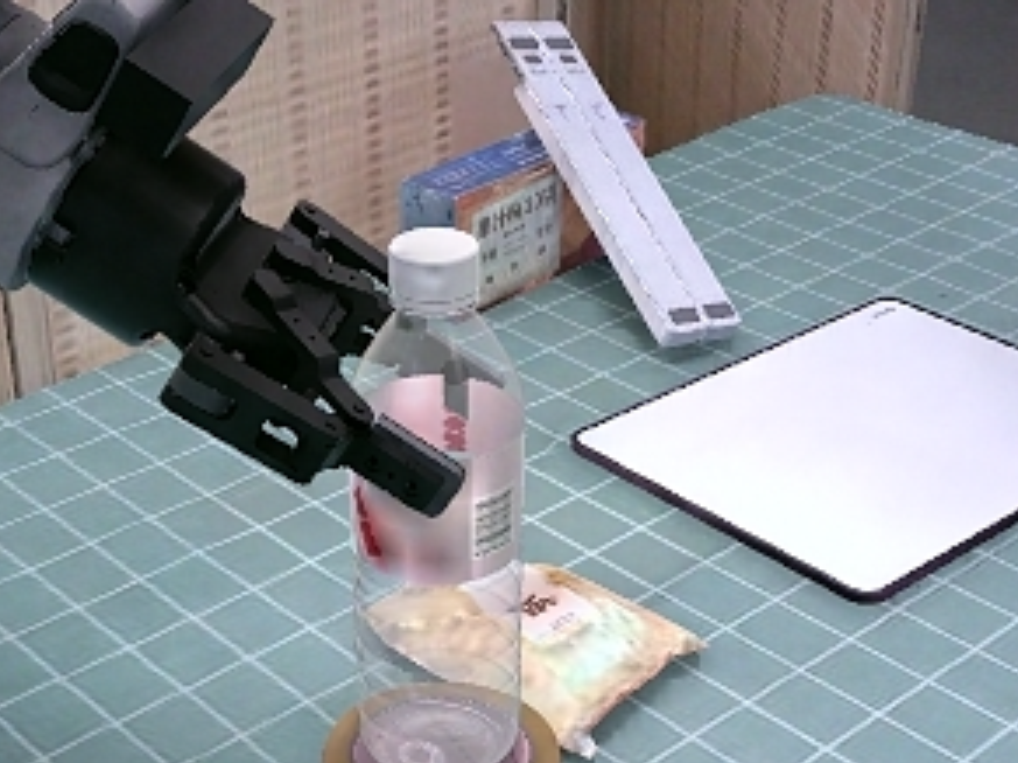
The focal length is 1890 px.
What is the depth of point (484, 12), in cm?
134.6
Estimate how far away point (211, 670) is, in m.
0.912
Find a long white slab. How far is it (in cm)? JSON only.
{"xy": [624, 180], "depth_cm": 124.5}
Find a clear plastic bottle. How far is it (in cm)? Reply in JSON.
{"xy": [425, 698], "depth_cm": 72.1}
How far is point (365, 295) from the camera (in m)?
0.702
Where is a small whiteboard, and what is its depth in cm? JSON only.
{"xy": [837, 449], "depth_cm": 108.7}
